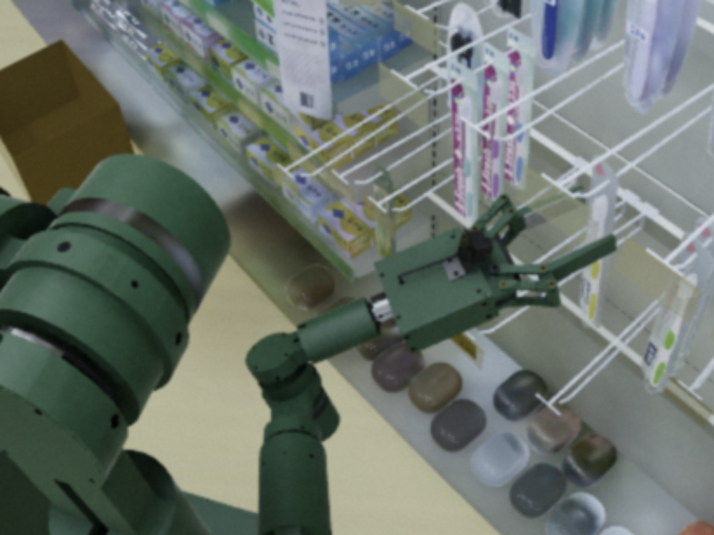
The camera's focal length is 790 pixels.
From the camera, how far is pixel (138, 211) (inches)? Roughly is fine.
=> 15 in
What's the distance to the lilac single toothbrush pack at (645, 0) from the camera position (inches)? Roughly is fine.
=> 22 in
Which is the far one, pixel (464, 426) or pixel (355, 303)?
=> pixel (464, 426)
